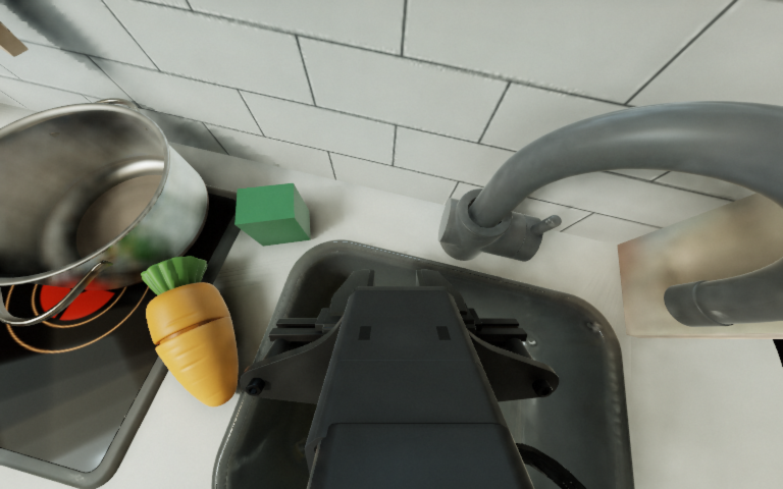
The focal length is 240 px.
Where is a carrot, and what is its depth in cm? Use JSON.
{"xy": [214, 358], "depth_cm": 13.7}
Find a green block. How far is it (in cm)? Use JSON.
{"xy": [281, 204], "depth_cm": 15.9}
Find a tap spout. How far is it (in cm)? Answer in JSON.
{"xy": [663, 136], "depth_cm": 7.0}
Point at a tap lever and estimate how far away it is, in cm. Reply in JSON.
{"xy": [531, 246], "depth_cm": 15.7}
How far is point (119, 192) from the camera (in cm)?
19.6
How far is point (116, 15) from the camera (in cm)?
12.2
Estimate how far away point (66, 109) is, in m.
0.158
